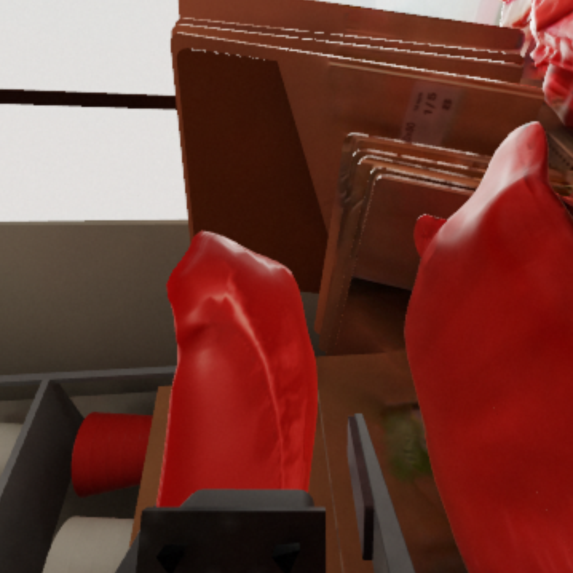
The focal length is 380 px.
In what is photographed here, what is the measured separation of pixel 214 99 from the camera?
0.775 metres

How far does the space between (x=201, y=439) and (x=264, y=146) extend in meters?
0.778

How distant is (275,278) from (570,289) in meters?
0.252

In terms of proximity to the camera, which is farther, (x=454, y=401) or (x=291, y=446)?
(x=454, y=401)

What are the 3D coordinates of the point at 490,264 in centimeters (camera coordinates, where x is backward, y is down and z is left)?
(-36.4, -2.2, -20.2)

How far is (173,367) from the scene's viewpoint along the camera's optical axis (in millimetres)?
1555

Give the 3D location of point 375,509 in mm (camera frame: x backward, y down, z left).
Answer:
(-114, 67, -27)

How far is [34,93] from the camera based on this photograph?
0.984 m

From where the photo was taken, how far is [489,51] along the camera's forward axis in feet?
2.436

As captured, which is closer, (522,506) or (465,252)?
(522,506)

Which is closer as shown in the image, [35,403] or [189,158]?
[189,158]

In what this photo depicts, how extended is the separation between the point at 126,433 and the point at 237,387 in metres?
1.507

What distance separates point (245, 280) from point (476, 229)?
0.318m

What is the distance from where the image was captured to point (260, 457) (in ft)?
0.491

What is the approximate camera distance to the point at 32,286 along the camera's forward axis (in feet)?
4.687

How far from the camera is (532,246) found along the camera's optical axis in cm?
33.0

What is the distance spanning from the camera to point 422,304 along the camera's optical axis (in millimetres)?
534

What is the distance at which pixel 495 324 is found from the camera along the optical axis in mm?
358

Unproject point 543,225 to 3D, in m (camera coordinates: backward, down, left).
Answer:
(-0.331, -0.055, -0.233)

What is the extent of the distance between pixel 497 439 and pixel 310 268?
0.690 m

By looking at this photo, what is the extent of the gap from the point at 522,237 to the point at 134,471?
1.494 metres

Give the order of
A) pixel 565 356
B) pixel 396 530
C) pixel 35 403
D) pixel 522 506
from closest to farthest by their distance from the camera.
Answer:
pixel 396 530 → pixel 565 356 → pixel 522 506 → pixel 35 403

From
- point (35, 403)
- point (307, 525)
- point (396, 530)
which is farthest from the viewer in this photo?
point (35, 403)
